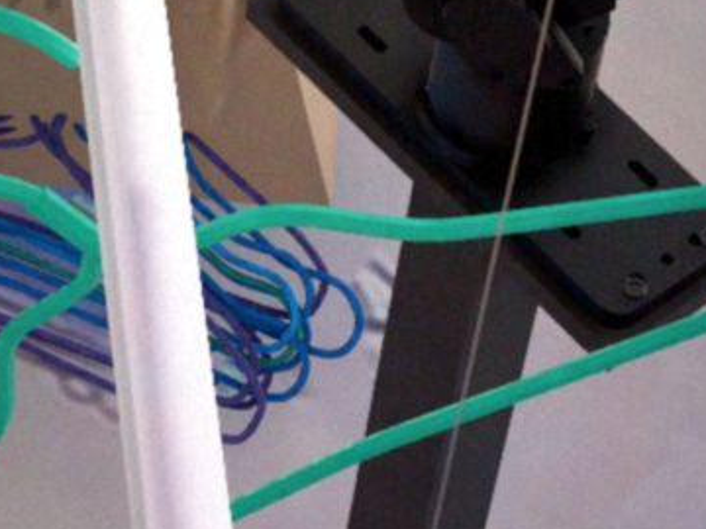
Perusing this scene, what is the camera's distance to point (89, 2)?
989 millimetres

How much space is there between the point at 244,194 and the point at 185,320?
6.517 feet

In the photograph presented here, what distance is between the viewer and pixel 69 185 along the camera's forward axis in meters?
2.924

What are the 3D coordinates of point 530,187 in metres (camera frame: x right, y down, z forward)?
(0.067, -0.029, 1.639)

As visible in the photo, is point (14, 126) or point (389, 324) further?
point (14, 126)

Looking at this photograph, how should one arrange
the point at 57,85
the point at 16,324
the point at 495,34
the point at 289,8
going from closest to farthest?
1. the point at 16,324
2. the point at 495,34
3. the point at 289,8
4. the point at 57,85

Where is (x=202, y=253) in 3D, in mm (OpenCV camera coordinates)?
(-98, -7, 2838)

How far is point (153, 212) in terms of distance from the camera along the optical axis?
0.955 meters

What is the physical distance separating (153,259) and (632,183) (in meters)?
0.714

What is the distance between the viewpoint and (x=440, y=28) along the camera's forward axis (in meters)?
1.573

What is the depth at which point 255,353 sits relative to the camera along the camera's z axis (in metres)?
2.817

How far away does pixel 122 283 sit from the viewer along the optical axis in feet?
3.099

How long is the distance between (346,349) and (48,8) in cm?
30.2

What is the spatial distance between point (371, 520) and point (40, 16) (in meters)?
0.921

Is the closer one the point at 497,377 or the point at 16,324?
the point at 16,324

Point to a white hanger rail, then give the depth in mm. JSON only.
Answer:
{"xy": [118, 22], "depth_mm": 985}

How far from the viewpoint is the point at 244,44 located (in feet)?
9.056

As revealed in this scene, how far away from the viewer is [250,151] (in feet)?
9.432
